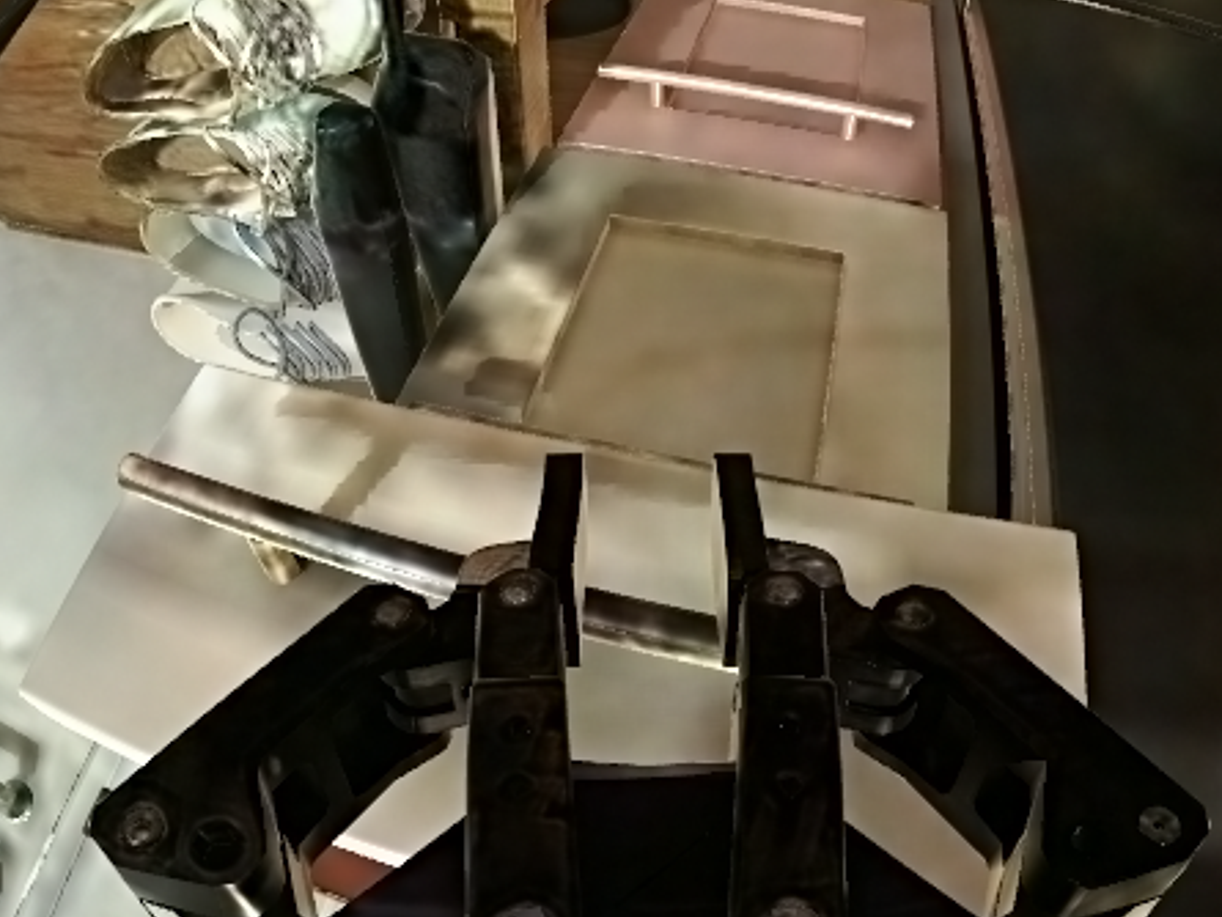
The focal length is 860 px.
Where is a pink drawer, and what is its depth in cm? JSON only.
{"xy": [849, 105], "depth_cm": 51.0}
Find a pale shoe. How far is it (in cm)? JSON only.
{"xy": [229, 48], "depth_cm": 40.3}
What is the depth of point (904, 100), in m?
0.57
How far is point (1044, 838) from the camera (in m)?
0.08
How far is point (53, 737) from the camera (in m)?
0.80
